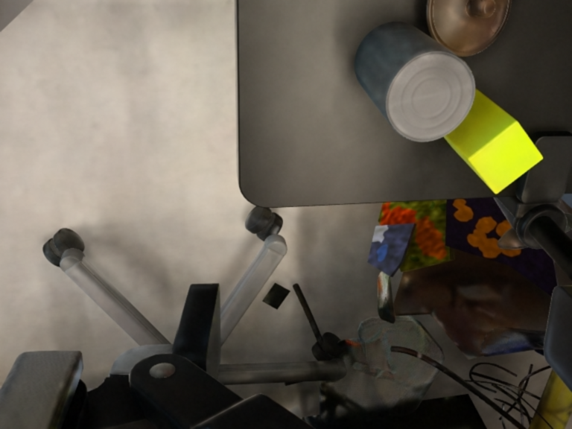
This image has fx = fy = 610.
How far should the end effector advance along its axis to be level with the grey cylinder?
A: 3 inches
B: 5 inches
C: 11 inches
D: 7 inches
B
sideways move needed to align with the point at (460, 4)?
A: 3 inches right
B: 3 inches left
A
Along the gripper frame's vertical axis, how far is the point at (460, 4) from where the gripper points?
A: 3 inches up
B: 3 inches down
A
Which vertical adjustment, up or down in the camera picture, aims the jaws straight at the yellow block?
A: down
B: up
B
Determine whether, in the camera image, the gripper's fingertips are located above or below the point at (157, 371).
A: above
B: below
A
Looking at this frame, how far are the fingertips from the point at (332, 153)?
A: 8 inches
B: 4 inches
A
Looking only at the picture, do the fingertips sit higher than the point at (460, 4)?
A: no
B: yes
A
